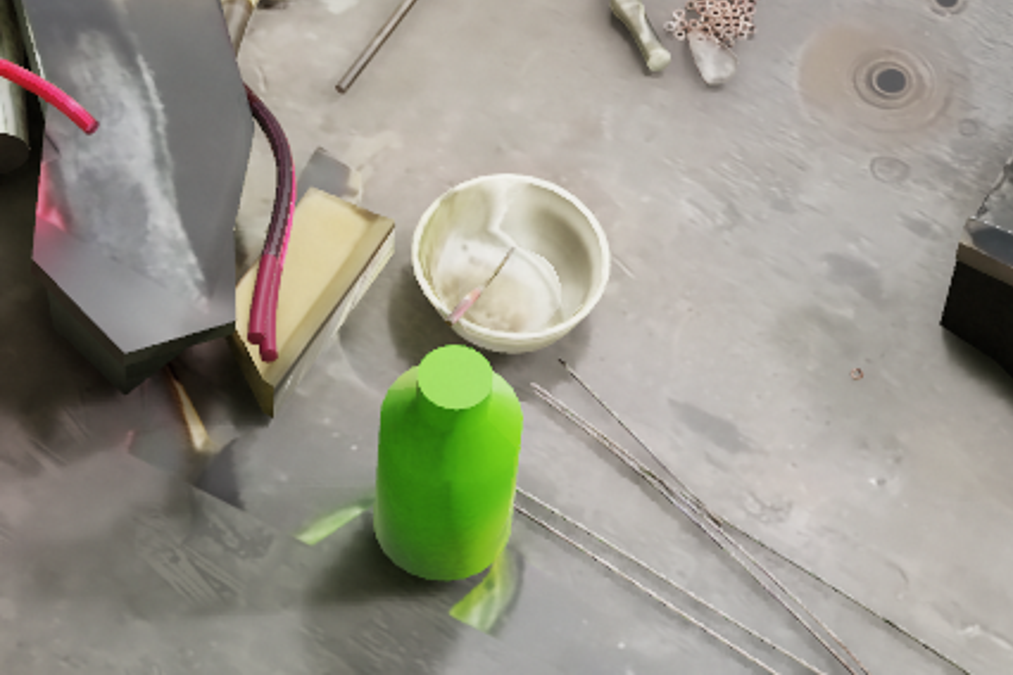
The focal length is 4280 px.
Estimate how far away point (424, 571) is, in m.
1.41
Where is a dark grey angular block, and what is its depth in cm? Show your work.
Location: (172, 84)
Edges: (42, 156), (254, 136)
Size in pixels = √((254 − 42)² + (156 − 136)²) = 213 px
Actual size ≈ 7.3 cm
Depth = focal length × actual size ÷ size in pixels = 4280 × 7.3 ÷ 213 = 146.7 cm
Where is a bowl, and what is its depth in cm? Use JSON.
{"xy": [567, 281], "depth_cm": 148.5}
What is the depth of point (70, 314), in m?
1.44
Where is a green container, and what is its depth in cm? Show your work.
Location: (431, 528)
Edges: (378, 456), (517, 469)
Size in pixels = √((517 − 378)² + (469 − 456)²) = 140 px
Actual size ≈ 4.5 cm
Depth = focal length × actual size ÷ size in pixels = 4280 × 4.5 ÷ 140 = 137.6 cm
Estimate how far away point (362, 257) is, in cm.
146.3
